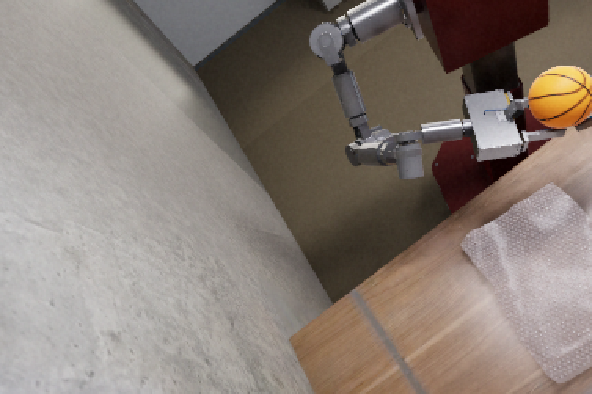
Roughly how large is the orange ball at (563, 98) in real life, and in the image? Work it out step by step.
Physical size: about 11.7 cm
Endpoints: (540, 74), (584, 119)
Apparent size = sqrt((584 - 540)^2 + (119 - 74)^2) = 63 px
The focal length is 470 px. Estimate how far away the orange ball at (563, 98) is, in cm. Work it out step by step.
Distance = focal length * physical size / apparent size = 470 * 11.7 / 63 = 87.3 cm
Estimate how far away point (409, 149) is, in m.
0.984
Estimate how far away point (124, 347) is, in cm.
62.4
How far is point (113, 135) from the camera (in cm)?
110.3
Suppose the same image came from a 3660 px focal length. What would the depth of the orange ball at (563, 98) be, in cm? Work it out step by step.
Distance = focal length * physical size / apparent size = 3660 * 11.7 / 63 = 679.7 cm
